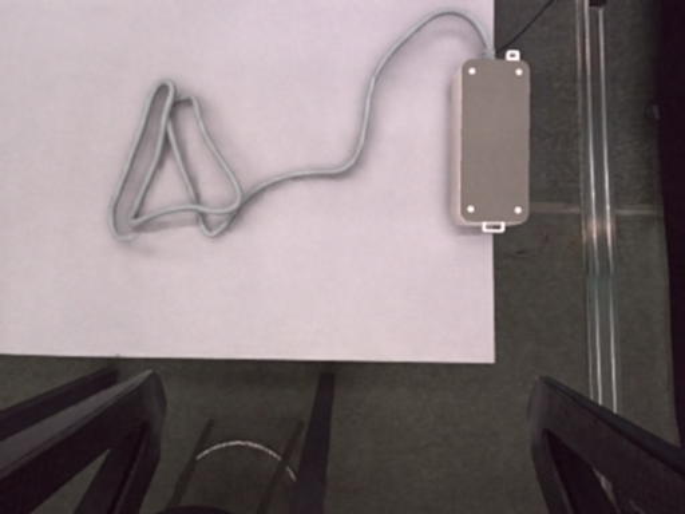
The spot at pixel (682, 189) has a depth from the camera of 93cm.
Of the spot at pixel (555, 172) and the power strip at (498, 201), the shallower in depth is the power strip at (498, 201).
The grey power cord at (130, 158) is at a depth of 37cm.
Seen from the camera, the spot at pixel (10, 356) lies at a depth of 102cm.
